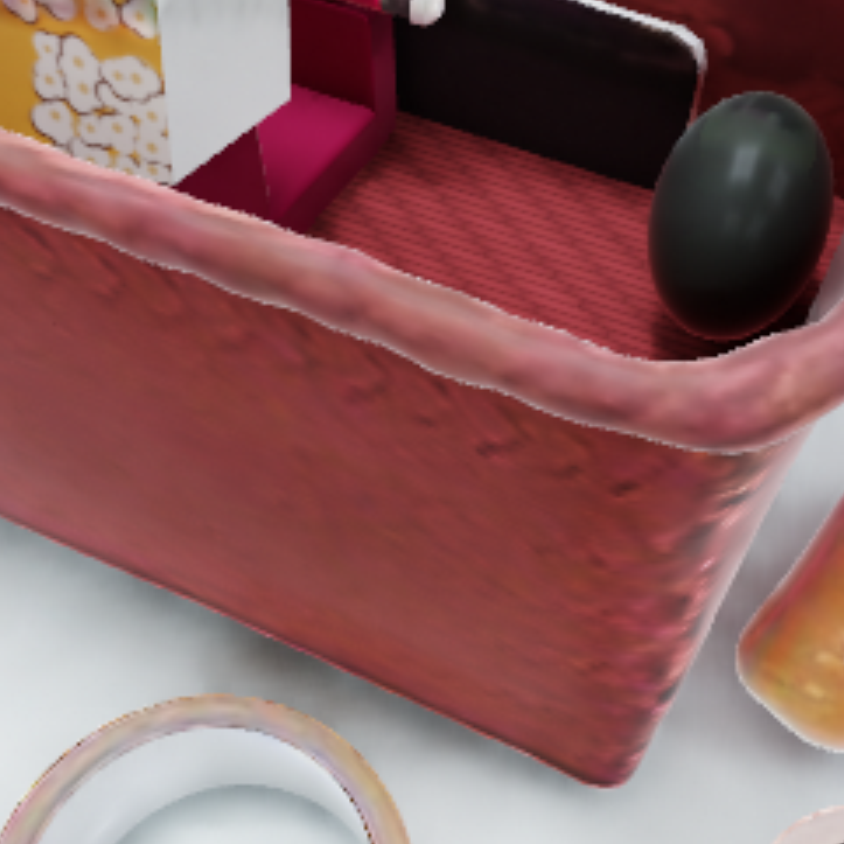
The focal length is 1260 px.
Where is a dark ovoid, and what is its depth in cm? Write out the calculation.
Position in the image: (768, 152)
Endpoints: (740, 95), (740, 339)
Span in the image = 339 - 95 = 244 px
Actual span ≈ 7.0 cm
Depth = focal length × actual span / span in the image = 1260 × 7.0 / 244 = 36.1 cm
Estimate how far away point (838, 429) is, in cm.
39.2
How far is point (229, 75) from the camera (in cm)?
34.0
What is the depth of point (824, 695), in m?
0.306
